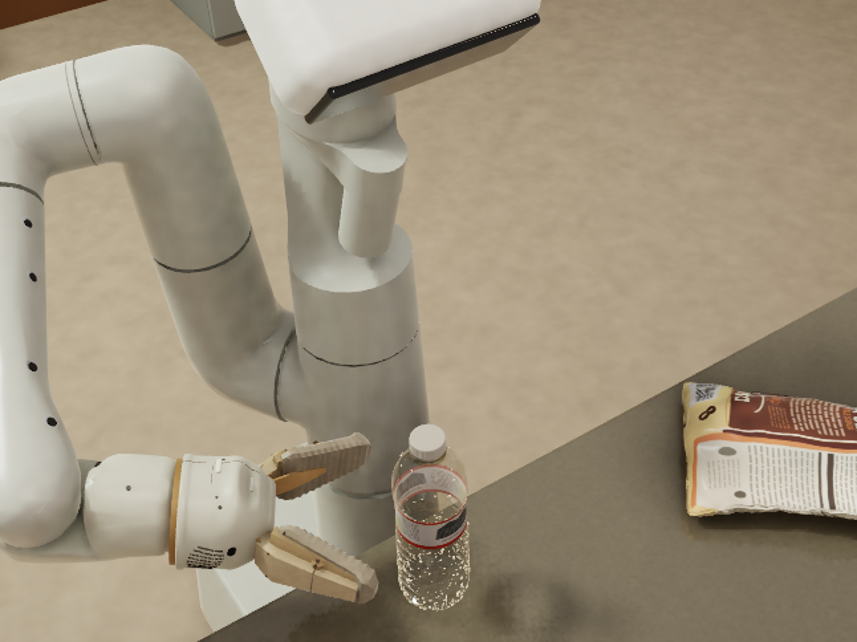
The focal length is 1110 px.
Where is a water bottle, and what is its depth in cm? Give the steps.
Pixel: (446, 565)
Endpoints: (395, 529), (468, 527)
Apparent size = √((468 - 395)² + (529 - 527)²) = 73 px
Physical size ≈ 6.1 cm
Distance = focal length · physical size / apparent size = 1110 · 6.1 / 73 = 92.8 cm
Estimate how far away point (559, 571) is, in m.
1.019
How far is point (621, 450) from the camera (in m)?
1.129
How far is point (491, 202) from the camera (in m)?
2.884
